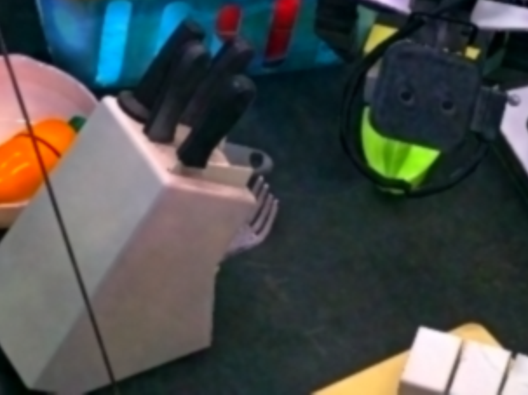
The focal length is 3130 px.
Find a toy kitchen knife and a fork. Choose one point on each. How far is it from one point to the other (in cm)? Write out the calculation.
Toy kitchen knife: pixel (180, 91), depth ≈ 153.8 cm
Fork: pixel (236, 247), depth ≈ 158.0 cm
Gap across the image ≈ 8.6 cm
Depth gap = 158.0 - 153.8 = 4.2 cm
Total distance = sqrt(gap across the image^2 + depth gap^2) = sqrt(8.6^2 + 4.2^2) = 9.6 cm
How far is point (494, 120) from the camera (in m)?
1.488
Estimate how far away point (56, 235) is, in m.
1.570
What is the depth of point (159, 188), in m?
1.524
